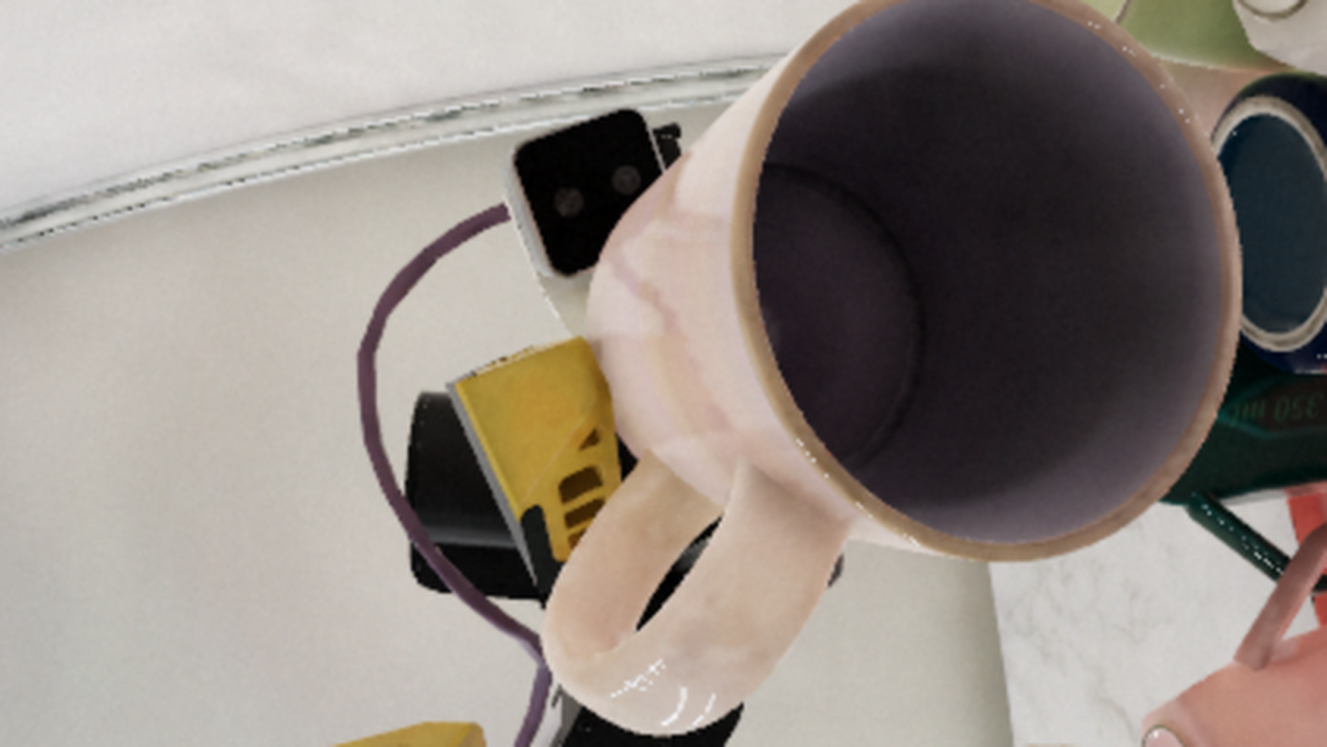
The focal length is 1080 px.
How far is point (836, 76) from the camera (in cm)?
17.8
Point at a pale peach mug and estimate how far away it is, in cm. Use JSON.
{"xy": [889, 287], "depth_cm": 25.5}
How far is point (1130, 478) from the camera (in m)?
0.162
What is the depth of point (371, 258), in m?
0.845
